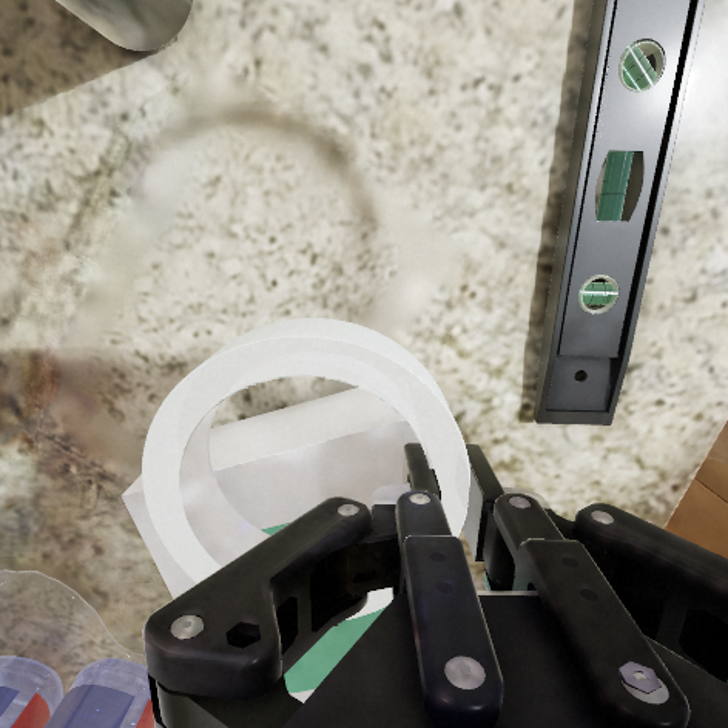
Q1. I need to know which of the spot at (114, 96) and the spot at (142, 588) is farther from the camera.
A1. spot at (142, 588)

Q2. Could you estimate how far the black spirit level at (630, 121) is from the camera? [inches]
A2. 9.1

Q3. Determine whether the spot at (725, 60) or the spot at (187, 628) is closer to the camera.
A3. spot at (187, 628)

Q4. how much deeper in the frame is the spot at (273, 492) than the spot at (188, 724)
[inches]
A4. 5.5

Q5. Looking at this photo, what's the depth of the spot at (384, 483)? [inches]
A5. 8.5

